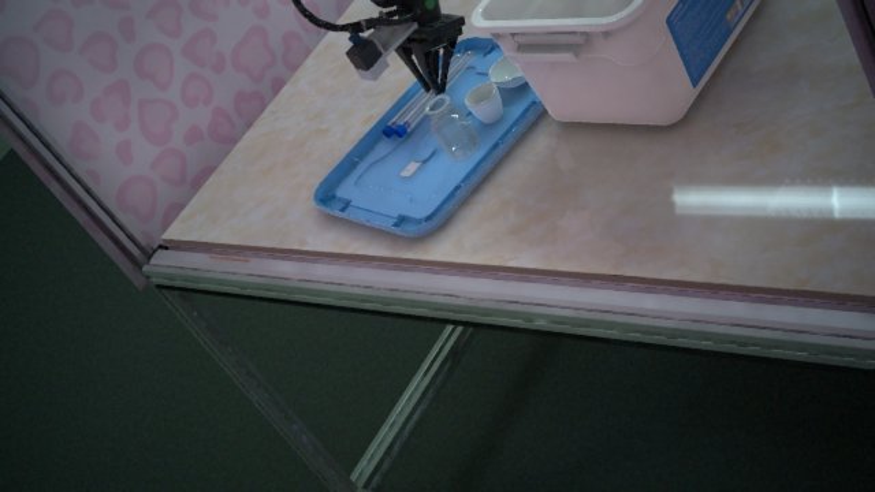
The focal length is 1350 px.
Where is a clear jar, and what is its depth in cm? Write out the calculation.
Position in the image: (457, 138)
Edges: (433, 99), (471, 158)
Size in the image = sqrt((471 - 433)**2 + (158 - 99)**2) = 70 px
Actual size ~ 8.6 cm
Distance from the camera = focal length * actual size / size in the image = 1350 * 8.6 / 70 = 165.9 cm
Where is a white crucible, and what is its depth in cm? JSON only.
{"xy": [488, 108], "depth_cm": 166.0}
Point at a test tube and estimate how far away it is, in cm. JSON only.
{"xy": [429, 97], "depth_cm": 176.0}
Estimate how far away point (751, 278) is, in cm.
128.4
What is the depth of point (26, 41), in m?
1.806
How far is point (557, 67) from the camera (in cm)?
153.0
